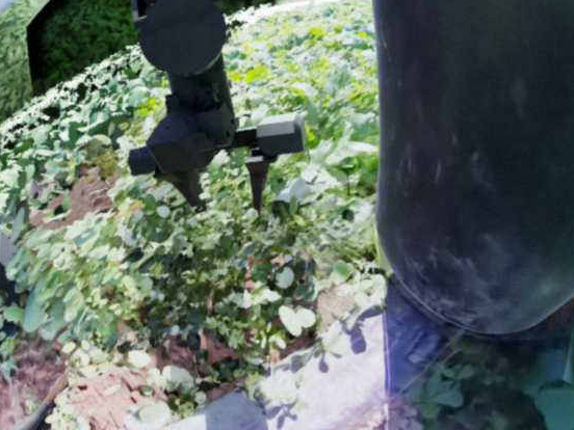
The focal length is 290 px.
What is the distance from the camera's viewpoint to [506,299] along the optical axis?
0.583ft

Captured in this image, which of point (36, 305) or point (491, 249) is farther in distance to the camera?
point (36, 305)

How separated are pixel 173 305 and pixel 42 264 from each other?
0.241 metres

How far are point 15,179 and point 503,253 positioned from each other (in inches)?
46.82

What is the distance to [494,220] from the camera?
0.490 ft

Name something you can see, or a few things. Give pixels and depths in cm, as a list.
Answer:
- leafy plant (80, 231): 27.9 cm
- small leafy weed (211, 252): 30.2 cm

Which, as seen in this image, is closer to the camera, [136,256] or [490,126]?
[490,126]

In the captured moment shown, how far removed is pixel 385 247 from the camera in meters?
0.300

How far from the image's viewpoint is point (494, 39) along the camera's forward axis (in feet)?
0.304

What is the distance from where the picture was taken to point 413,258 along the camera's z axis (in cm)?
24.3

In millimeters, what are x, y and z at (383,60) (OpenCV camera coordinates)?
(71, -112, 186)

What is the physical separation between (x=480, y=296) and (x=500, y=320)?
0.043 meters

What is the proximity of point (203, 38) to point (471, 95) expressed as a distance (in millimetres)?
159

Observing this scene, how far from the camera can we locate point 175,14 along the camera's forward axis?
14.7cm

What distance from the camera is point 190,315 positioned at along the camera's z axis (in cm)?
28.3

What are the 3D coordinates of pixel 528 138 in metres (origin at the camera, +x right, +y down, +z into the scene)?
(0.119, -0.038, 0.107)

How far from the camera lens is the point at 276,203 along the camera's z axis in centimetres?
31.0

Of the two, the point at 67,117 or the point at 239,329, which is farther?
the point at 67,117
